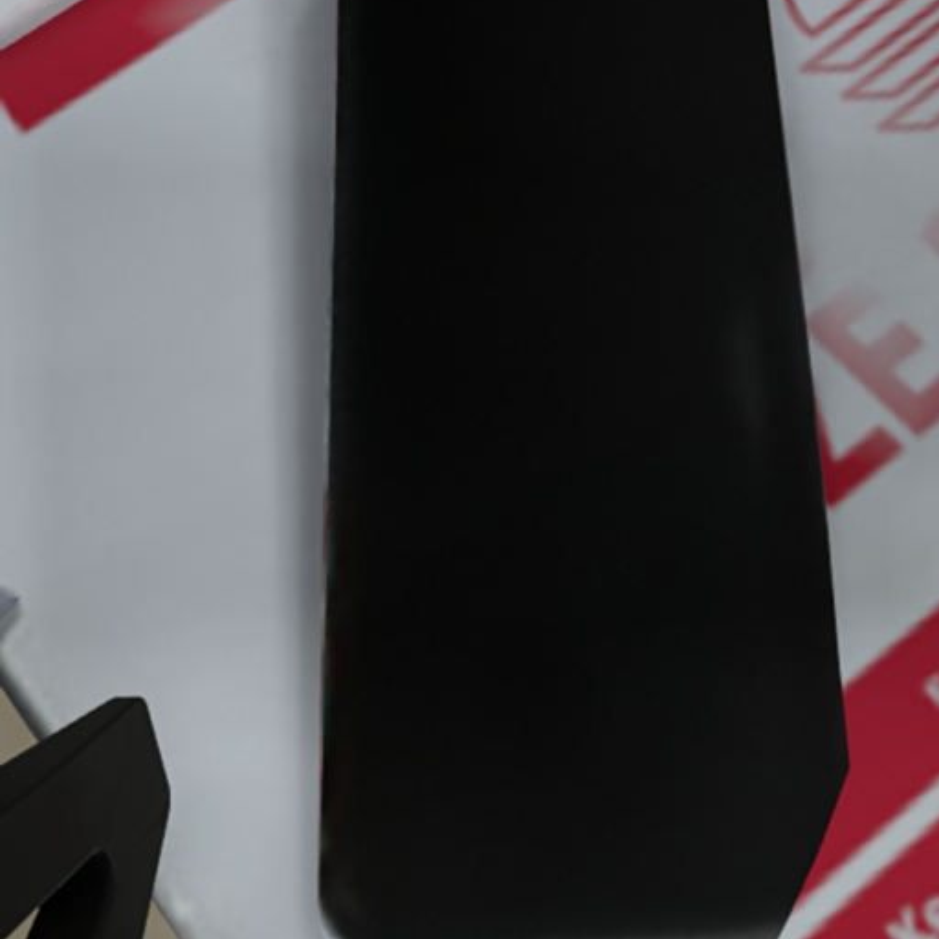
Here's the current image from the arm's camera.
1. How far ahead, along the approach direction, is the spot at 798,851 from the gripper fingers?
about 34 millimeters
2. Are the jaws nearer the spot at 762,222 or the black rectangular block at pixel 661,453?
the black rectangular block at pixel 661,453
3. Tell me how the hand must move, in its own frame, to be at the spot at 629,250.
right: 5 millimeters, up: 15 millimeters, forward: 98 millimeters
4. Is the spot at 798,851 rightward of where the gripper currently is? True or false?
true
